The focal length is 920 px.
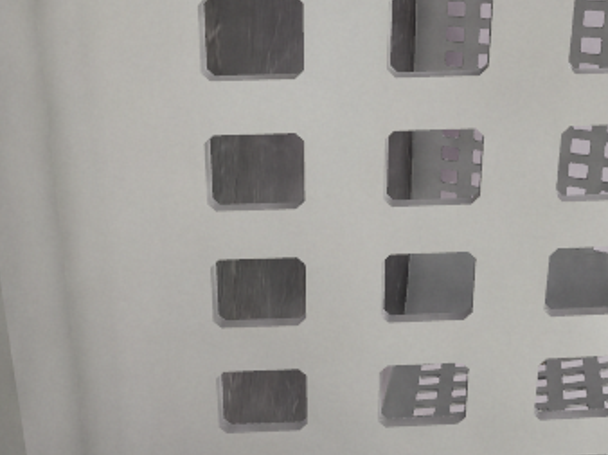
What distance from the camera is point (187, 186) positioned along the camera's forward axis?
72mm

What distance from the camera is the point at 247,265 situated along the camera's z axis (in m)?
0.204

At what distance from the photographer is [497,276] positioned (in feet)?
0.248

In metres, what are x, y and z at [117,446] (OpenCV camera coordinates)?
(-0.016, 0.019, 0.081)

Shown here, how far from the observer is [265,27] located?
0.202 m

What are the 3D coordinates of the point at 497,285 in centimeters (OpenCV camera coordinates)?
(1.6, 0.5, 7.6)

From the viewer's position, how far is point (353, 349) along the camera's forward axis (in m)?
0.078

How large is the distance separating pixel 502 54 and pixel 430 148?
337mm

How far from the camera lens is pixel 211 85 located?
6.9 cm

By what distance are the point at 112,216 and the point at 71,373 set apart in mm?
14

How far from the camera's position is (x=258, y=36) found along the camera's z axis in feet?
0.649

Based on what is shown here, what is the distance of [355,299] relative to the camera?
0.249 ft

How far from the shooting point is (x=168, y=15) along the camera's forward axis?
67 millimetres

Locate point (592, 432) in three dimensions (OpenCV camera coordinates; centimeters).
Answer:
(2.6, 1.9, 8.2)

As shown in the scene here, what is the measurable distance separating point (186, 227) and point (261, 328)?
0.011 m

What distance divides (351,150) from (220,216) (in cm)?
1.2

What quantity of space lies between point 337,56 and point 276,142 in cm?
14.8
